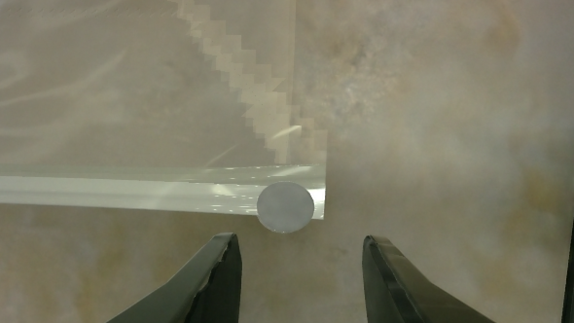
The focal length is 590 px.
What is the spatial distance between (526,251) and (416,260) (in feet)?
0.134

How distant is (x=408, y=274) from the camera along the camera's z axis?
11.2cm

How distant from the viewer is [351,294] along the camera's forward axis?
223mm

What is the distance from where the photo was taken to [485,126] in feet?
0.745

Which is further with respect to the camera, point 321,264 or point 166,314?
point 321,264

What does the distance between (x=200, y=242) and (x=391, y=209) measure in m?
0.075

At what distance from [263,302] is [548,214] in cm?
11.3

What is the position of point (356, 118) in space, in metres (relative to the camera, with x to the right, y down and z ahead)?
(0.027, -0.017, 0.230)

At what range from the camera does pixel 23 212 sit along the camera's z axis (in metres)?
0.233

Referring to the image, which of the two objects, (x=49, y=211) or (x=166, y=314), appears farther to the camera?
(x=49, y=211)

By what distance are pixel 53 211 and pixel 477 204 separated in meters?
0.165

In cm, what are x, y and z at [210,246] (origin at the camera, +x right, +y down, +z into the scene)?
(-1.7, 1.9, 13.2)

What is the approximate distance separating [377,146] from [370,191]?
18 millimetres

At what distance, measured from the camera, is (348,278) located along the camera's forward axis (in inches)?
8.80

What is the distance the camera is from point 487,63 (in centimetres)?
23.0

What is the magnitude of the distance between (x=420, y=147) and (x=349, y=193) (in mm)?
33

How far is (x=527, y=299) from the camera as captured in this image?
0.719 ft

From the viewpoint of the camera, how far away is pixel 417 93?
0.754 ft

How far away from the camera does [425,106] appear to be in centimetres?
22.9

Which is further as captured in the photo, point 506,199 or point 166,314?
point 506,199

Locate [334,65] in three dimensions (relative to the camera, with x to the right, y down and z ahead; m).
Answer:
(0.019, -0.038, 0.233)
